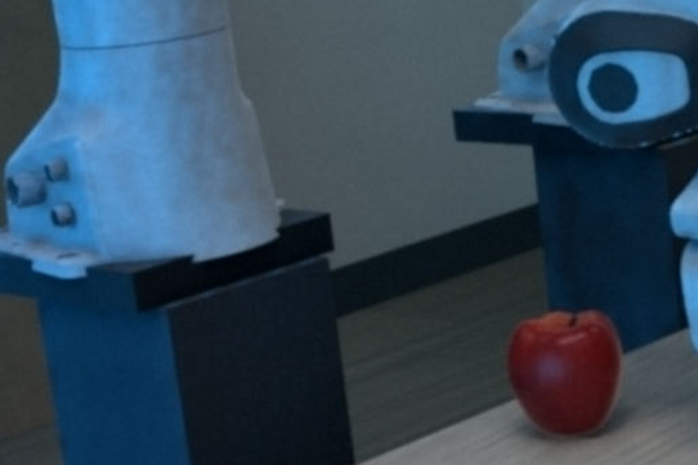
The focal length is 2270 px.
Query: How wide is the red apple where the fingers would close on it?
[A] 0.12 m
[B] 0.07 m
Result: [B] 0.07 m
